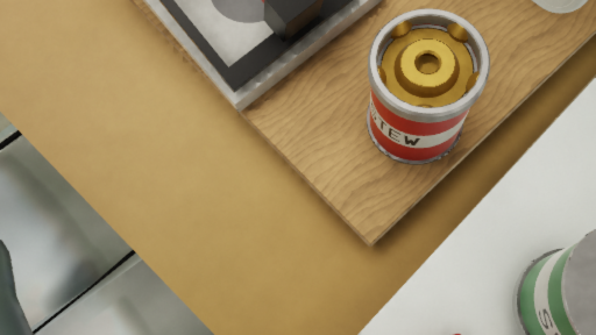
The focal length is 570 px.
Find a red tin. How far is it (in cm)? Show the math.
Position in the image: (396, 116)
Opposite edges: (370, 85), (484, 88)
Span in pixels = √((484 − 370)² + (88 − 85)²) = 114 px
Actual span ≈ 4.9 cm
Distance = focal length × actual span ÷ span in pixels = 570 × 4.9 ÷ 114 = 24.5 cm
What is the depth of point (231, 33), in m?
0.337
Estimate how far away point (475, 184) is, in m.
0.333
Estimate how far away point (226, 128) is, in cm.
34.9
